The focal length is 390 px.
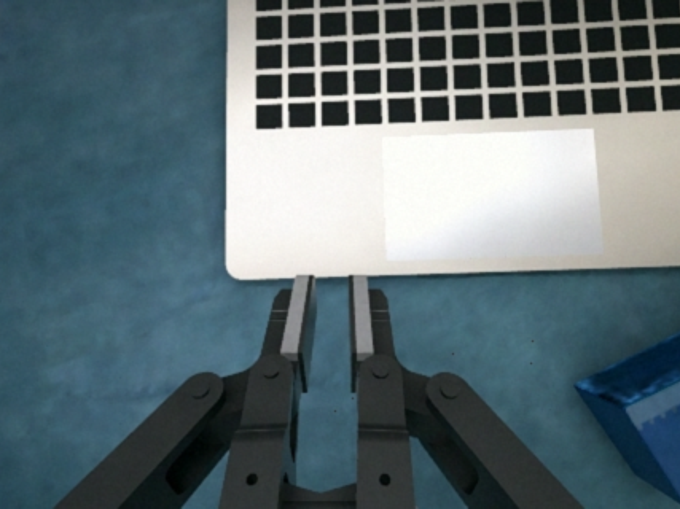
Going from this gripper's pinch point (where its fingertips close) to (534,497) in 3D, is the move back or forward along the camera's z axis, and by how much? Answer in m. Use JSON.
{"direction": "back", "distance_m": 0.062}

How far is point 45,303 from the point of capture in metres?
0.236

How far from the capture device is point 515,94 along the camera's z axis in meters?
0.221

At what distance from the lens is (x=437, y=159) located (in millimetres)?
221

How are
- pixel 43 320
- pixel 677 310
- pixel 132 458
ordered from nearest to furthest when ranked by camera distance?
pixel 132 458 → pixel 677 310 → pixel 43 320

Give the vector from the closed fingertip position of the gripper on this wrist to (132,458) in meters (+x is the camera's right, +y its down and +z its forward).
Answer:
(-0.045, 0.029, -0.053)

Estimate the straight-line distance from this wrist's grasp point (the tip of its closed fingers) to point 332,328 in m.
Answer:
0.082

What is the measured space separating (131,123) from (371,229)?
0.164m

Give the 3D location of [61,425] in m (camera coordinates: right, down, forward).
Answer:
(-0.160, 0.099, 0.228)

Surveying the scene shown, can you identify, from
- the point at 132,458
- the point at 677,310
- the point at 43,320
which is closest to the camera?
the point at 132,458

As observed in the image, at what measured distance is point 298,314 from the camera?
12.8 centimetres

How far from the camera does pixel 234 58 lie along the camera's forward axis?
234mm

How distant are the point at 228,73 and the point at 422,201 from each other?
0.138 m

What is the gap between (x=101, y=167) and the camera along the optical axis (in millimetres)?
243

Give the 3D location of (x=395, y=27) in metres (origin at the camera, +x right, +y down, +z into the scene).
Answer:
(0.033, -0.134, 0.229)

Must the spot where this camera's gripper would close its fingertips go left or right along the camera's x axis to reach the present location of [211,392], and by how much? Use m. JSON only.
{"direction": "left", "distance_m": 0.032}

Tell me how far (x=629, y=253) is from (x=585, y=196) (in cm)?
3.9

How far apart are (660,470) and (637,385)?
0.121ft

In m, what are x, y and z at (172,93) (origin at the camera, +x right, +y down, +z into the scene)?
(-0.104, -0.101, 0.245)

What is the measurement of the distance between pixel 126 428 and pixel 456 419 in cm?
20.6

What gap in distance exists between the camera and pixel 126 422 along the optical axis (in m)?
0.226

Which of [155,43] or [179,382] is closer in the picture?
[179,382]

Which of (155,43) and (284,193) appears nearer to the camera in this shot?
(284,193)

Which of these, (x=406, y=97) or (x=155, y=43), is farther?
(x=155, y=43)

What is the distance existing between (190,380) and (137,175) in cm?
17.7

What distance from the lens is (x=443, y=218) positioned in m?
0.218

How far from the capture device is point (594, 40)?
0.221 meters
